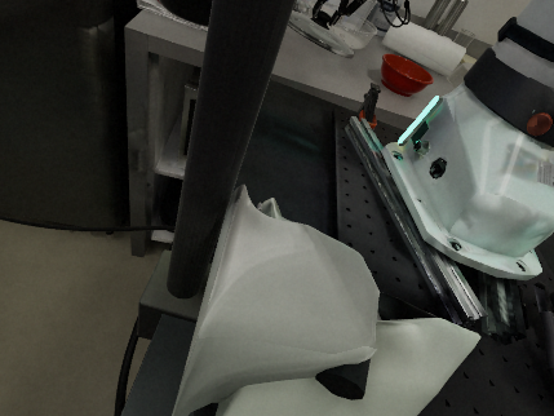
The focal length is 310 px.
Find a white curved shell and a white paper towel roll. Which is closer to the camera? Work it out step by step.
White curved shell: at (249, 357), depth: about 15.2 cm
White paper towel roll: at (444, 54), depth: about 112.9 cm
Depths: 15.2 < 112.9
Closer: white curved shell
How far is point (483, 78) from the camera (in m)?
0.312
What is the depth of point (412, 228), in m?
0.336
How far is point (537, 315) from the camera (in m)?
0.339
